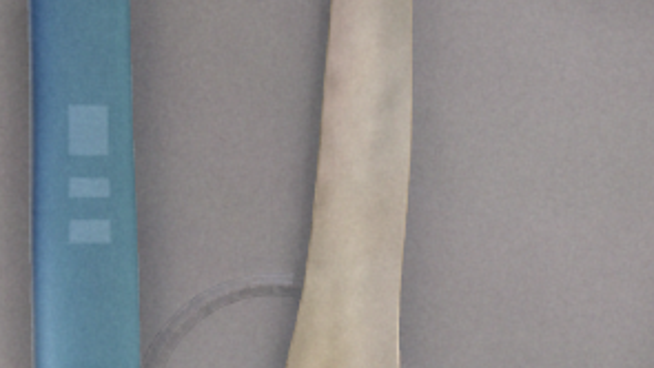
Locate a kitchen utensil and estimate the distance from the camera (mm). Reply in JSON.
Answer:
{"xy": [98, 134], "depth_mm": 157}

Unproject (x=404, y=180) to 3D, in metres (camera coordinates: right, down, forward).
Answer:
(0.011, 0.000, 0.162)

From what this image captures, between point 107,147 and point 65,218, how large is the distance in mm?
11

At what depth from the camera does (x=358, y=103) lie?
0.163 m

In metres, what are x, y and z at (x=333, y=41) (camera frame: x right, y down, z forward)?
(0.001, -0.020, 0.163)

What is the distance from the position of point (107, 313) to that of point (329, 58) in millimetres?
46

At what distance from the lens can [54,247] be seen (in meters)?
0.154

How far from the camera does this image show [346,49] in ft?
0.536

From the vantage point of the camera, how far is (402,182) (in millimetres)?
162

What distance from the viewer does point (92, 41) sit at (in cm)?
15.8

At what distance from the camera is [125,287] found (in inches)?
6.19

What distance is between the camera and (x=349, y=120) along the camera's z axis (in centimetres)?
16.3

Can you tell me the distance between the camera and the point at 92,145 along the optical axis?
0.157 meters

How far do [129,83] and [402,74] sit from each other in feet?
0.123
